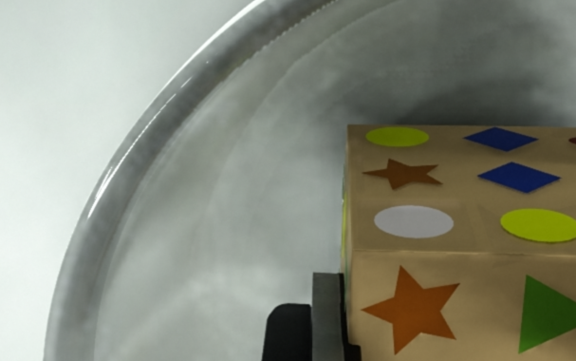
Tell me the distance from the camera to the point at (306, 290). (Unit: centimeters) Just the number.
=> 20.7
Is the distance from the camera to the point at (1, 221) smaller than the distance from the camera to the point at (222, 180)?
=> No
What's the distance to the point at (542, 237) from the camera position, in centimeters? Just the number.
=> 13.2
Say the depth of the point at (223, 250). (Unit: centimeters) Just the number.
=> 19.2
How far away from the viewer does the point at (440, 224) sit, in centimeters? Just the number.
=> 13.6
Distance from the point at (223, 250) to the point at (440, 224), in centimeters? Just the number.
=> 6.6
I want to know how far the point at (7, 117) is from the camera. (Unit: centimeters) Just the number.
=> 20.9
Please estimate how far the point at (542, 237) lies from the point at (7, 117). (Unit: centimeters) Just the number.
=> 12.4
